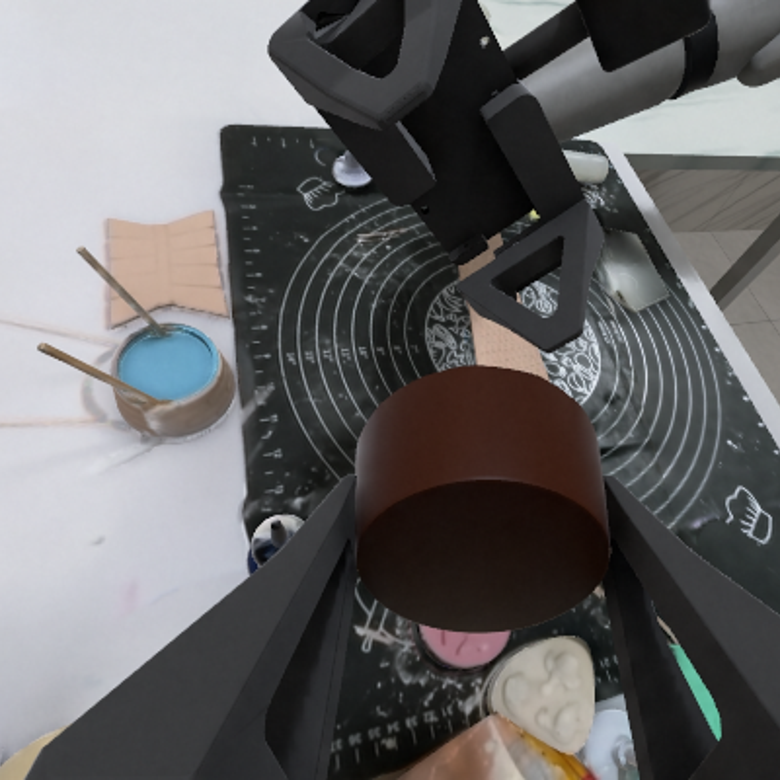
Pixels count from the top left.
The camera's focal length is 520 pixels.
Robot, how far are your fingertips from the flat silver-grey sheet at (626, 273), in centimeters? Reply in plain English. Estimated at 40.1 centimetres.
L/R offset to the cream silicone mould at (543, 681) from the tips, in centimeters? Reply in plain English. Approximately 4.1 centimetres right.
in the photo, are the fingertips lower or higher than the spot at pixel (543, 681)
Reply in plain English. In the photo, the fingertips appear higher than the spot at pixel (543, 681).
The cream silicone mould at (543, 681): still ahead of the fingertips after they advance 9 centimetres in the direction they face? no
